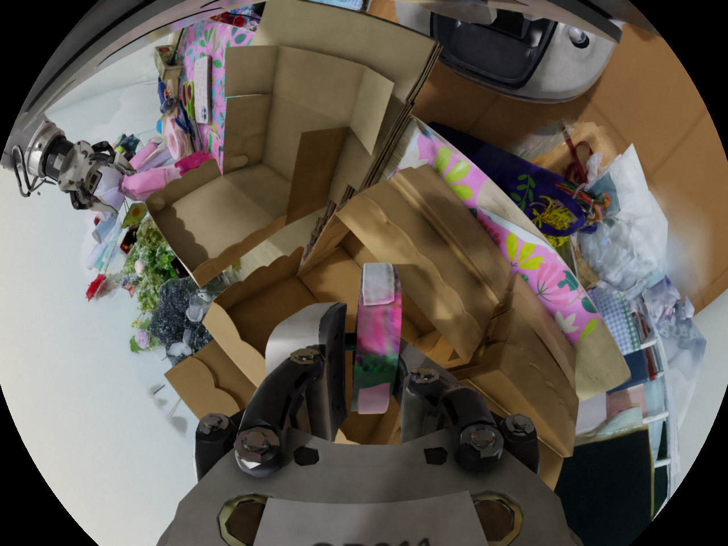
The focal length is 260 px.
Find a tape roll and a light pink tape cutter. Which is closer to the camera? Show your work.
Tape roll: pixel (373, 297), depth: about 10.3 cm
Light pink tape cutter: pixel (176, 137), depth: about 50.7 cm
Depths: 10.3 < 50.7
Closer: tape roll
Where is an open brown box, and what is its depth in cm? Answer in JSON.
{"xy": [305, 96], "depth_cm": 26.0}
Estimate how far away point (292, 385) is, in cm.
5.8
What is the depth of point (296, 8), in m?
0.197
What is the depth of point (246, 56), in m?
0.224
